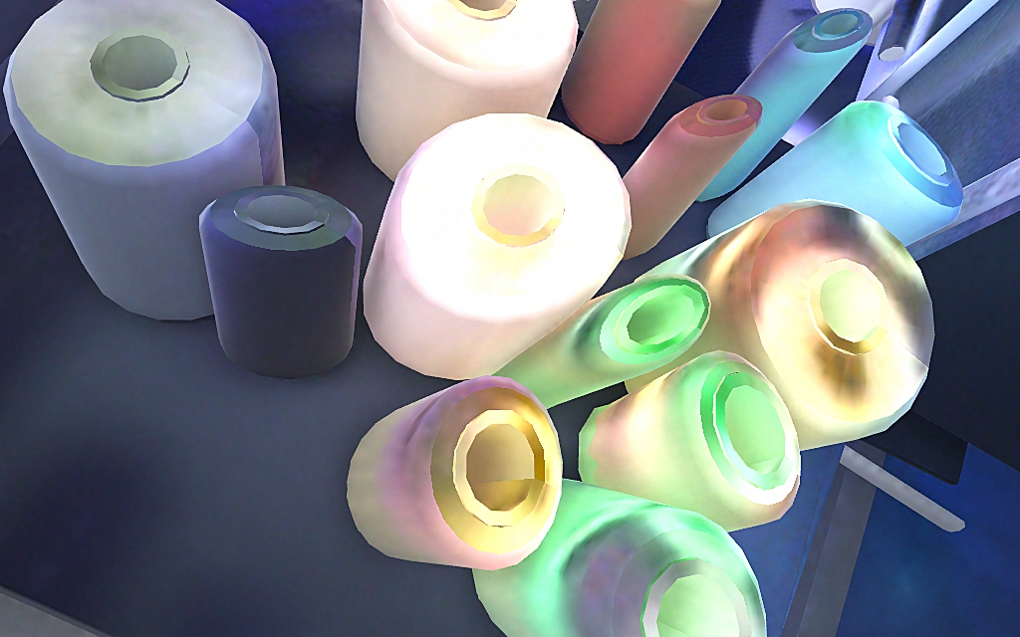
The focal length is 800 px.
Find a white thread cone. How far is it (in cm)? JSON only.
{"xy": [493, 201], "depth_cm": 22.1}
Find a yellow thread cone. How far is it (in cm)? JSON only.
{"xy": [465, 501], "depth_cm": 17.6}
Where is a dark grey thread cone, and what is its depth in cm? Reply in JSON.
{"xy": [286, 274], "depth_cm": 19.5}
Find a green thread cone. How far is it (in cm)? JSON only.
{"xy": [663, 319], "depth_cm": 22.1}
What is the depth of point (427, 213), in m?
0.198
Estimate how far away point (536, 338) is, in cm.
23.5
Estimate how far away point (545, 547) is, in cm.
21.5
